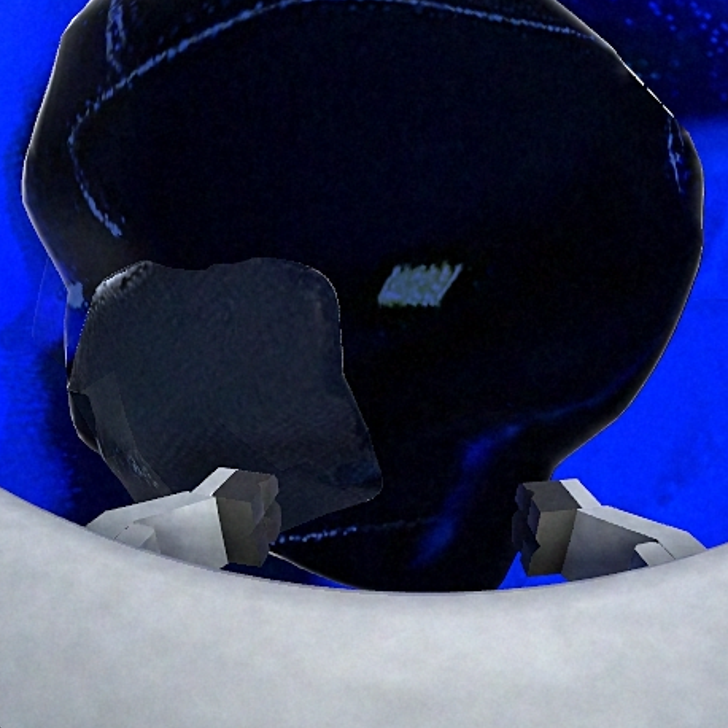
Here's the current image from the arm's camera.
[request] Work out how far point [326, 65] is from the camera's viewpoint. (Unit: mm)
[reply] 78 millimetres.
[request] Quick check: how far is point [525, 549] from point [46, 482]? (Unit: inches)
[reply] 10.5 inches.
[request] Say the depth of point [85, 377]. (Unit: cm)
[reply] 16.4 centimetres.
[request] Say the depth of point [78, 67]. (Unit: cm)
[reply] 8.8 centimetres.
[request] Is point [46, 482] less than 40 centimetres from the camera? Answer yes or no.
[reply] Yes.
